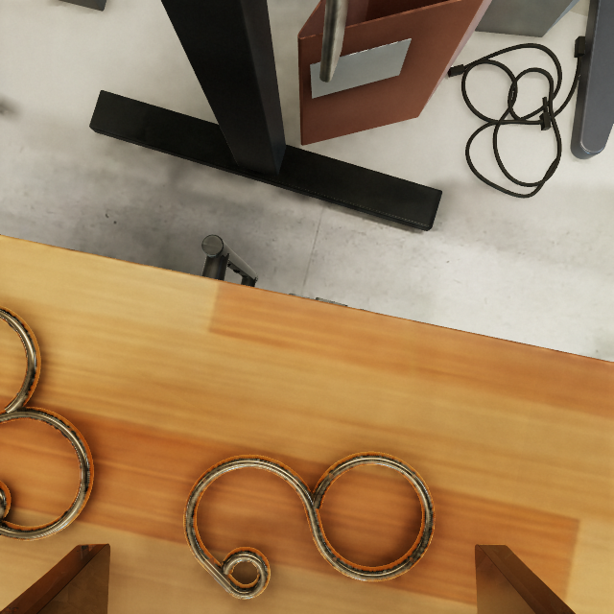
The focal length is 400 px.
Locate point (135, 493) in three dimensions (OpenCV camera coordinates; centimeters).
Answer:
(-5.0, 5.4, 11.8)

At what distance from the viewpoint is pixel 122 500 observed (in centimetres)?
11.8

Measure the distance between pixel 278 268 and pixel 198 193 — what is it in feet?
0.631

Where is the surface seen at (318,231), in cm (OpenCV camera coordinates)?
(2.1, -13.1, 70.4)

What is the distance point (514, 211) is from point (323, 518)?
2.380 ft

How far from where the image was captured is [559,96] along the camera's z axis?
0.712m

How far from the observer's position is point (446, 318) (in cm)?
70.0

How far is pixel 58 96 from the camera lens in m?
0.709

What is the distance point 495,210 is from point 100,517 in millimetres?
742

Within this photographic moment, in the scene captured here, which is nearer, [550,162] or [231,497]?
[231,497]

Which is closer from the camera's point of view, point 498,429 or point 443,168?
point 498,429

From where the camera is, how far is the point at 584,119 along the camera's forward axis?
2.229 feet

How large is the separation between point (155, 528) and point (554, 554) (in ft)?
0.380

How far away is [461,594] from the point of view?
4.60 inches

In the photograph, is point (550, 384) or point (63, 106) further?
point (63, 106)

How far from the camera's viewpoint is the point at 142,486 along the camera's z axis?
0.118 metres

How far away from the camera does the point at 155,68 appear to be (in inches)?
28.00
